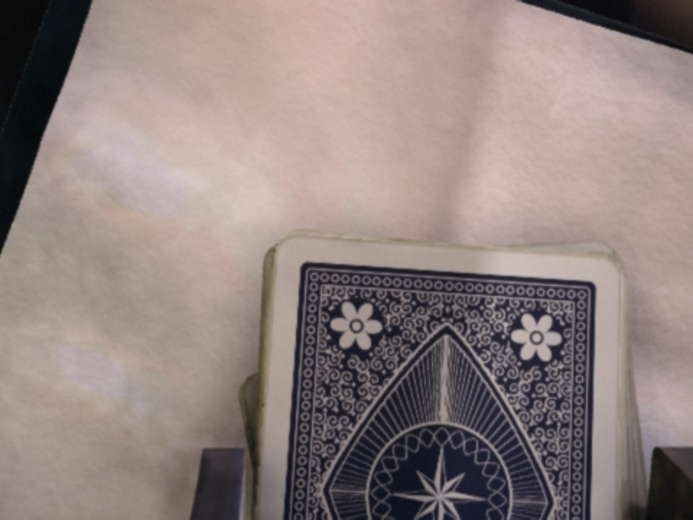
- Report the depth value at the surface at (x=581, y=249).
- 17.0 centimetres
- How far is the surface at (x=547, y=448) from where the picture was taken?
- 15.8 centimetres
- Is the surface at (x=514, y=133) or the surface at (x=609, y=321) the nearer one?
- the surface at (x=609, y=321)
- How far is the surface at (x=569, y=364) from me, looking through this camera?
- 16.0 centimetres
